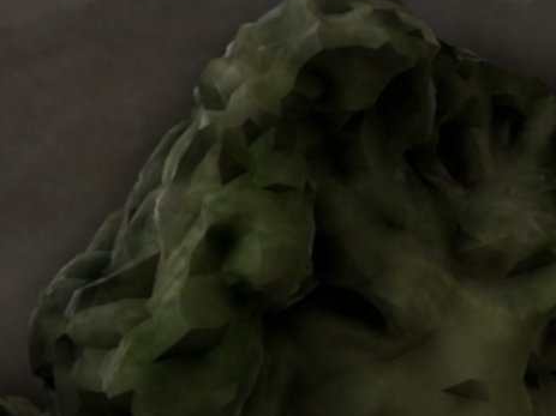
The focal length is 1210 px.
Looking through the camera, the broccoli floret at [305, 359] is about 8.9cm away.
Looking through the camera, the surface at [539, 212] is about 9.3cm away.
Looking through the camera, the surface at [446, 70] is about 9.2cm away.
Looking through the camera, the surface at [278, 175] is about 8.2cm away.
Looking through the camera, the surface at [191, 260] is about 8.2cm away.
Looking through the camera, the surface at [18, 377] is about 13.9cm away.
